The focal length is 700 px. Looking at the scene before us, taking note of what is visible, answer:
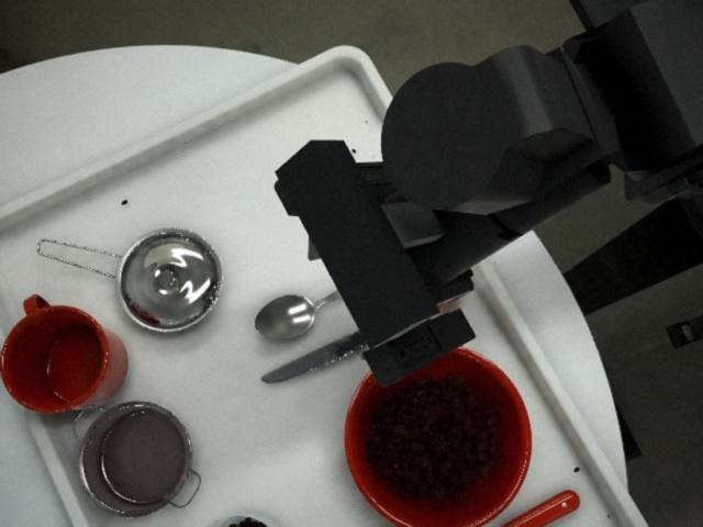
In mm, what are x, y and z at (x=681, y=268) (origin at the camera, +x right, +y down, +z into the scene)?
(394, 6, 841)

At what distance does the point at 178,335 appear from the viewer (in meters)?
0.681

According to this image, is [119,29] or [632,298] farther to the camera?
[119,29]

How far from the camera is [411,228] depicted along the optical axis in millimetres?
327

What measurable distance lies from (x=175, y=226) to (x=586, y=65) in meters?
0.479

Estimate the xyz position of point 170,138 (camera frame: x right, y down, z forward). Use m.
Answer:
(-0.180, -0.124, 0.702)

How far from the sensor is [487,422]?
641mm

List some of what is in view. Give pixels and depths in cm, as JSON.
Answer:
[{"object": "small steel pot", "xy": [146, 459], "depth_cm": 65.3}, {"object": "red cup", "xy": [40, 349], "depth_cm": 65.3}, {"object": "small steel pan", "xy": [201, 240], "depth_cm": 67.5}, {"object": "spoon", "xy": [280, 317], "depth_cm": 67.9}]

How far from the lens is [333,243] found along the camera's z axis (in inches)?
11.93

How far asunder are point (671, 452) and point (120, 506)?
112.5cm

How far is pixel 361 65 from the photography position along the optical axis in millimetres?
723

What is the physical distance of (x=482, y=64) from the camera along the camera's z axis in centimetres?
26.3

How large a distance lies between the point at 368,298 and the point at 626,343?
1.253 m

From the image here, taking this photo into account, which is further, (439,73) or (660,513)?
(660,513)

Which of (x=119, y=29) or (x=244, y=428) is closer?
(x=244, y=428)

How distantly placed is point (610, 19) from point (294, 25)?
1.019 m

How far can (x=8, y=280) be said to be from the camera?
69.0 centimetres

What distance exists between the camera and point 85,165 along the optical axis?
0.725m
